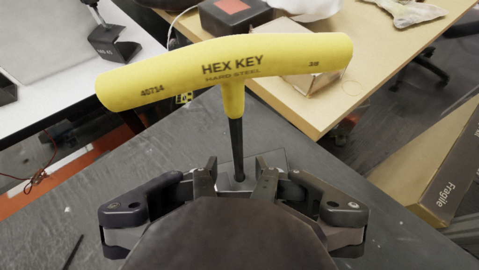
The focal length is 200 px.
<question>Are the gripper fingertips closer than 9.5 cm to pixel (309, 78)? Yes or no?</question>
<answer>No.</answer>
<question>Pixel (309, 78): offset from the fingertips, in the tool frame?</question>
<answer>You'd move 10.9 cm to the right, 9.4 cm up and 12.2 cm forward.</answer>
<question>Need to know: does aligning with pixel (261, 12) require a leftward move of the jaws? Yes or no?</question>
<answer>No.</answer>
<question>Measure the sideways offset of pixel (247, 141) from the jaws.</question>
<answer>Looks like 1.6 cm to the right.</answer>
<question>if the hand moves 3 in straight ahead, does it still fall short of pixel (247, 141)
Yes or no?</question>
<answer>Yes.</answer>
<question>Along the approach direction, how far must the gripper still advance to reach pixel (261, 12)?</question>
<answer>Around 23.1 cm forward.</answer>
